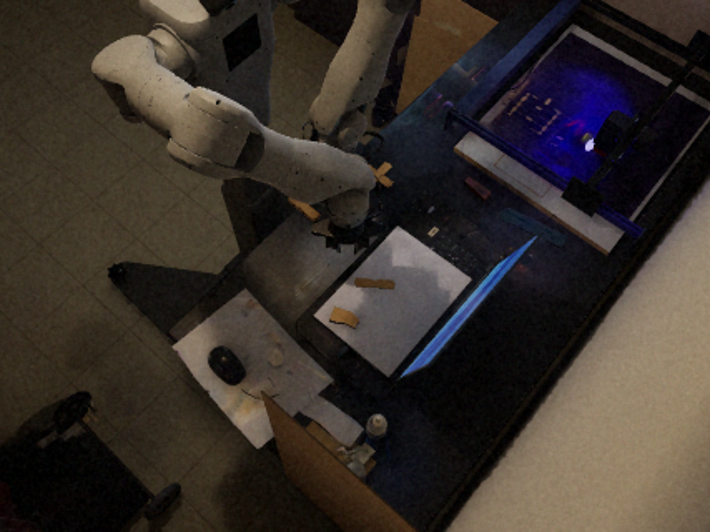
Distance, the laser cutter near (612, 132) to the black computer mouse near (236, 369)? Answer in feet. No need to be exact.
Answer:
Roughly 3 feet in a straight line.
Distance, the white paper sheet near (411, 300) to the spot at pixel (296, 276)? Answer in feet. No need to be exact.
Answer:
Roughly 1 foot in a straight line.
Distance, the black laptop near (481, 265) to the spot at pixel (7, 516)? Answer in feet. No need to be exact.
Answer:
Roughly 5 feet in a straight line.
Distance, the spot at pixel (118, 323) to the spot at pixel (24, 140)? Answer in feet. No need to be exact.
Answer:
Roughly 3 feet in a straight line.
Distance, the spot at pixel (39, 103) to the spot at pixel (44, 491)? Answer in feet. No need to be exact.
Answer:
Roughly 5 feet in a straight line.
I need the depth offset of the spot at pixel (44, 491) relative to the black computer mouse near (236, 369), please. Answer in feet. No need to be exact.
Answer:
The gap is 2 feet.
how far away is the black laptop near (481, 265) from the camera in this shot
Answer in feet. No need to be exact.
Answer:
Roughly 5 feet from the viewpoint.
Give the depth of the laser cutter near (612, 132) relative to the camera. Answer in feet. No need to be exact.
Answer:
The camera is 5 feet from the laser cutter near (612, 132).
